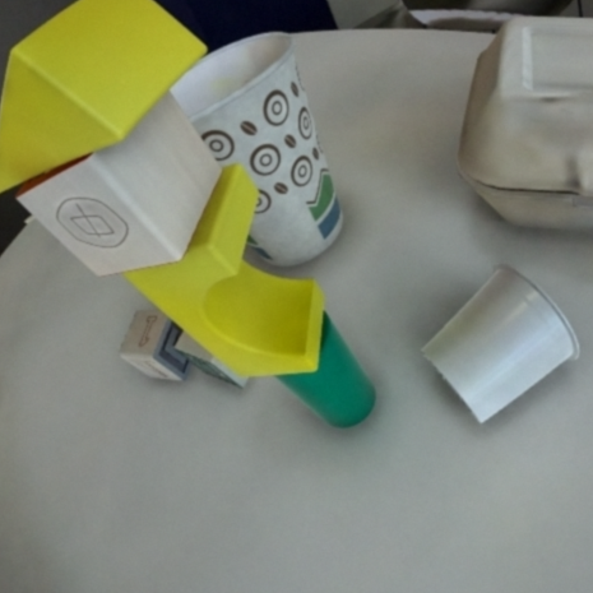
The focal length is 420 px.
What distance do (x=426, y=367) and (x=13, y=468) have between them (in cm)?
30.7

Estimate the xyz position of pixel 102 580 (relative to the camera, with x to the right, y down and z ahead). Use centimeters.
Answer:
(-11.0, 15.3, 17.9)

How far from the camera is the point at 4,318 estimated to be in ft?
1.323

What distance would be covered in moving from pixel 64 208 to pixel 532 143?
15.8 cm

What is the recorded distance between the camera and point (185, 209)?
0.289 ft

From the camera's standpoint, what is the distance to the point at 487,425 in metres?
0.153

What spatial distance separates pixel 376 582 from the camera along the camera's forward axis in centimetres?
13.5

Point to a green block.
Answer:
(330,392)

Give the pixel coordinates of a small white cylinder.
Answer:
(503, 362)

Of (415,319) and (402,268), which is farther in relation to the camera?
(402,268)

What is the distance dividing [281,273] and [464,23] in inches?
47.27

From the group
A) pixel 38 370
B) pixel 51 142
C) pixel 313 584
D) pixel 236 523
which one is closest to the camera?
pixel 51 142

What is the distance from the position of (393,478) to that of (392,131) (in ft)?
0.785

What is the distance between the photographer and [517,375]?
12.9 centimetres

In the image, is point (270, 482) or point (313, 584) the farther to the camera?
point (270, 482)

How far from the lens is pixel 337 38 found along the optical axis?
0.457 metres

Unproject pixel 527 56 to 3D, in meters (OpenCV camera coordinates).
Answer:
(0.107, -0.117, 0.159)

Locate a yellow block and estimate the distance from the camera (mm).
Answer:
(100, 61), 56 mm

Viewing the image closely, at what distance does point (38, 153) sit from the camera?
0.224 ft

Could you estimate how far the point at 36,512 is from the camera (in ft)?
0.739
